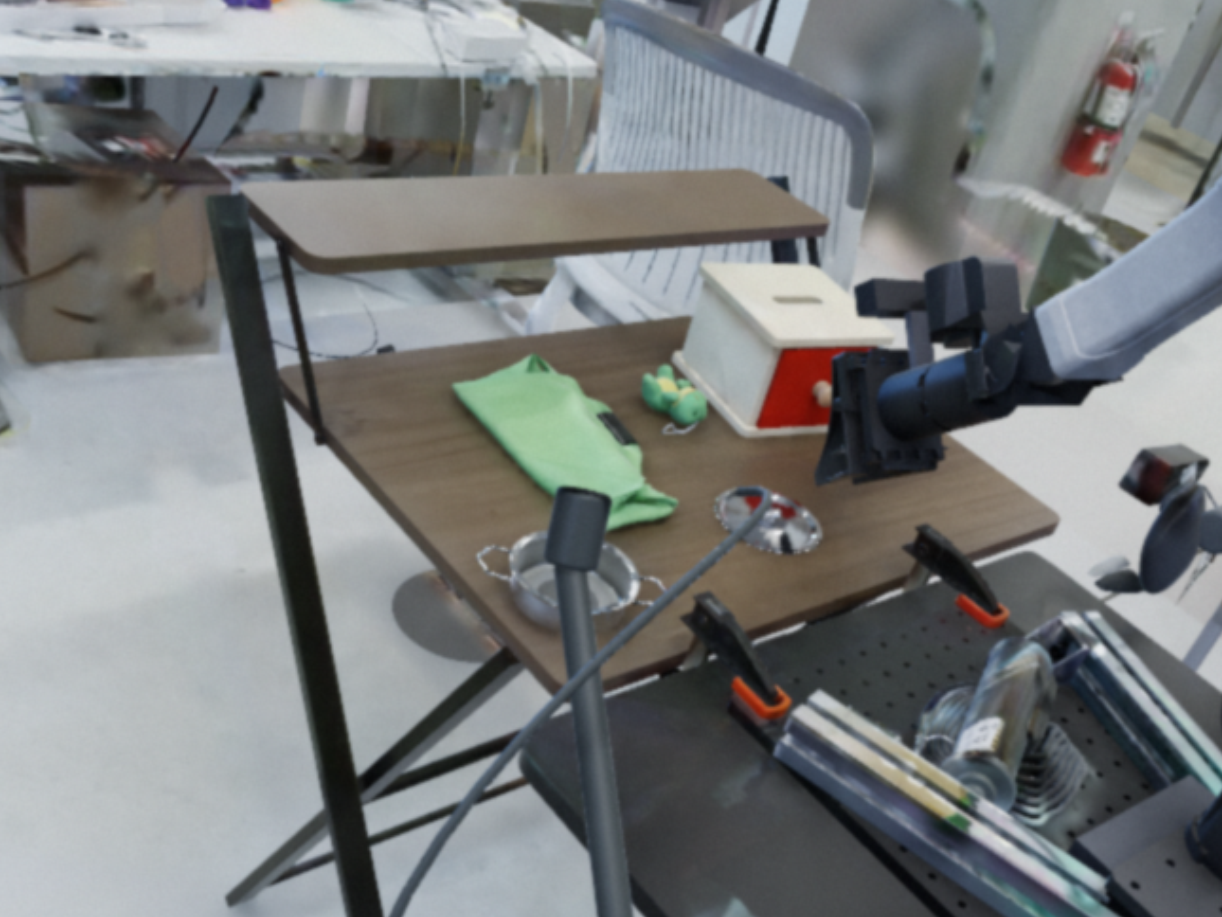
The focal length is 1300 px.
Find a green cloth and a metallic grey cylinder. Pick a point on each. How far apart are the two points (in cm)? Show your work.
Green cloth: pixel (556, 432), depth ≈ 113.6 cm
Metallic grey cylinder: pixel (1025, 692), depth ≈ 92.5 cm
Difference in the image plane ≈ 40.8 cm
Depth difference = 113.6 - 92.5 = 21.1 cm
Distance = sqrt(difference in the image plane^2 + depth difference^2) = sqrt(40.8^2 + 21.1^2) = 45.9 cm
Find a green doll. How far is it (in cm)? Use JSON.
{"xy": [677, 402], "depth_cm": 122.7}
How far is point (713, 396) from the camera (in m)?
1.285
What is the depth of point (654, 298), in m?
1.908
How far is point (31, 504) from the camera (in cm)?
198.0
